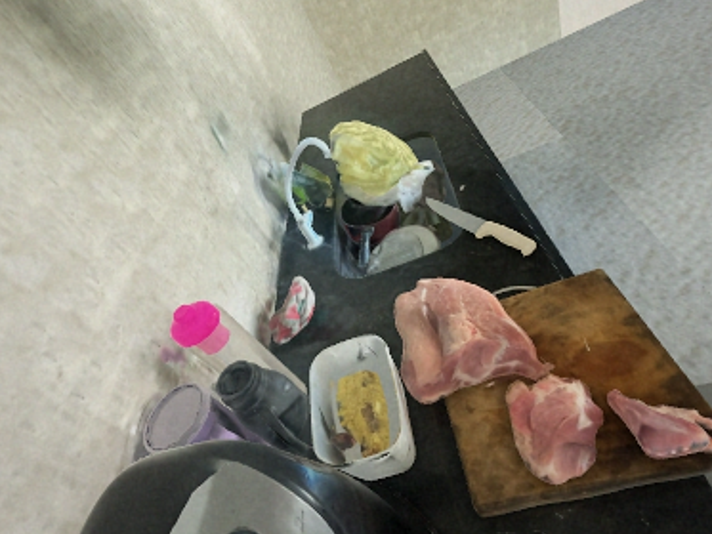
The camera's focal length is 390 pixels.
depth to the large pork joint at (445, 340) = 586 mm.
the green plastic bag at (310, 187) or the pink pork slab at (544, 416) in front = The pink pork slab.
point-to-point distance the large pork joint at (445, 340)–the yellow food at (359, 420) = 173 mm.
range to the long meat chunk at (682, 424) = 424 mm.
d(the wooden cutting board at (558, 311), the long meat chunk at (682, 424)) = 213 mm.
